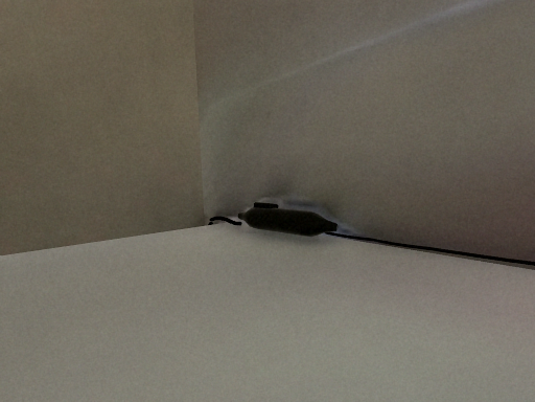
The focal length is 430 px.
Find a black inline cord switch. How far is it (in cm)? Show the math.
Location: (306, 227)
Endpoints: (286, 233), (290, 209)
Size in the image = sqrt((290 - 286)^2 + (233 - 209)^2) = 24 px
Real size: about 1.6 cm
Distance from the camera = focal length * real size / size in the image = 430 * 1.6 / 24 = 28.7 cm
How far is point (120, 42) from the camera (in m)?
0.33
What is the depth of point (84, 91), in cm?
31.1
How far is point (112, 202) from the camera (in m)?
0.33
